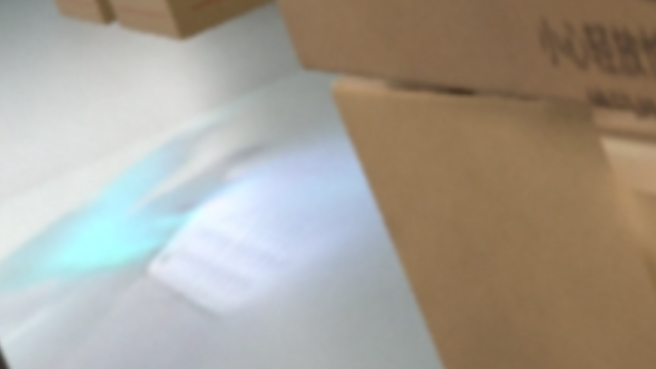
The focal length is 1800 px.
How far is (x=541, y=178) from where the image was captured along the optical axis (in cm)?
48.8

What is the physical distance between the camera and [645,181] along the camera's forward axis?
0.43m

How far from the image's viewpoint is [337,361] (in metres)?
1.46

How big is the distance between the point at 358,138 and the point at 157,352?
3.517ft

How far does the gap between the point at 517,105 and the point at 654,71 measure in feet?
0.32

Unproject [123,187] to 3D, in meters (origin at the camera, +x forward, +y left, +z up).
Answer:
(2.371, 0.271, -0.004)

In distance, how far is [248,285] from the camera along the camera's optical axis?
1.75 m

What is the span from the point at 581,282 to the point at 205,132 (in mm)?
2034

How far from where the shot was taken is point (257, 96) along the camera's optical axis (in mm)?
2626

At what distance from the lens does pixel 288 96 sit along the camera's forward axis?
2.55 meters

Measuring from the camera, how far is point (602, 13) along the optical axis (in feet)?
1.31

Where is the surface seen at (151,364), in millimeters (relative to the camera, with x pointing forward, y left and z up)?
(1625, 161, -164)

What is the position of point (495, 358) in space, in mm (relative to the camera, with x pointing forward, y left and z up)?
(585, -54, -56)

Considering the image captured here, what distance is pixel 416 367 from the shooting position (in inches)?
54.66

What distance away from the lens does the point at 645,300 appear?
46.5 cm
